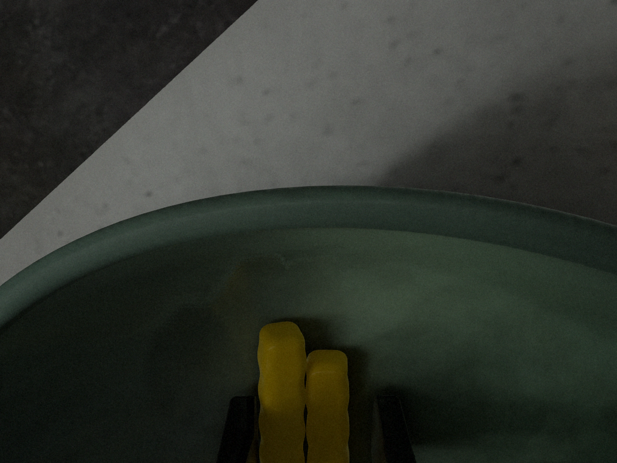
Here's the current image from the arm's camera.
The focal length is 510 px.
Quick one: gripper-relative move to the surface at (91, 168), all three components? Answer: 6.8 centimeters to the left; 6.5 centimeters up; 3.5 centimeters forward
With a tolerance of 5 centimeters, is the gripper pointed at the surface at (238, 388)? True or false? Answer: true
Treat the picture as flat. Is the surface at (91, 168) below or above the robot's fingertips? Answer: above
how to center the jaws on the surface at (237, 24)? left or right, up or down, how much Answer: 2.0 centimeters to the left; 10.5 centimeters up
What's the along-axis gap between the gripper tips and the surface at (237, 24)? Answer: 2.4 centimeters
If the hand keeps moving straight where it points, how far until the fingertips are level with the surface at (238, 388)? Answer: 0.5 centimeters
